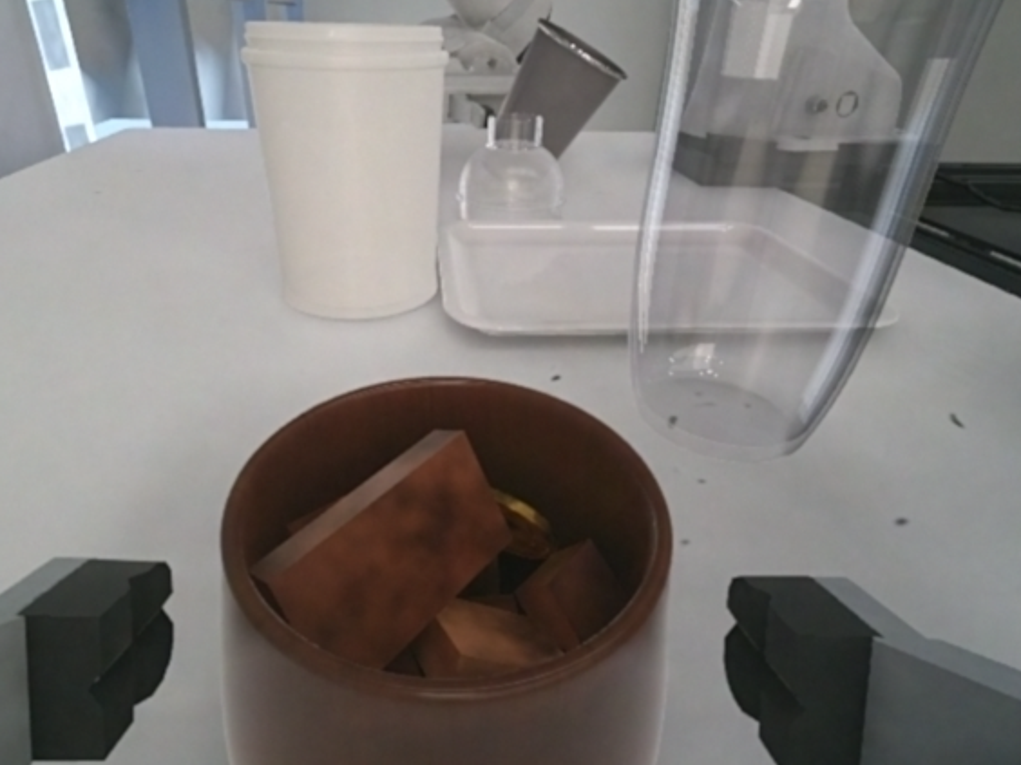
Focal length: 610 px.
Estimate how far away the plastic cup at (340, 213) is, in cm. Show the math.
Physical size ≈ 13.9 cm
Opposite edges: (338, 319), (345, 23)
Apparent size = √((345 − 338)² + (319 − 23)²) = 296 px
Depth = focal length × physical size ÷ apparent size = 610 × 13.9 ÷ 296 = 28.6 cm
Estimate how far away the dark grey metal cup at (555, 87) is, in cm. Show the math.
Physical size ≈ 7.3 cm
Opposite edges: (523, 61), (591, 116)
Apparent size = √((591 − 523)² + (116 − 61)²) = 87 px
Depth = focal length × physical size ÷ apparent size = 610 × 7.3 ÷ 87 = 51.2 cm
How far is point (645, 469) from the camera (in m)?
0.097
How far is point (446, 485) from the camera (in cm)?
11.0
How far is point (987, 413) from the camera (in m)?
0.260
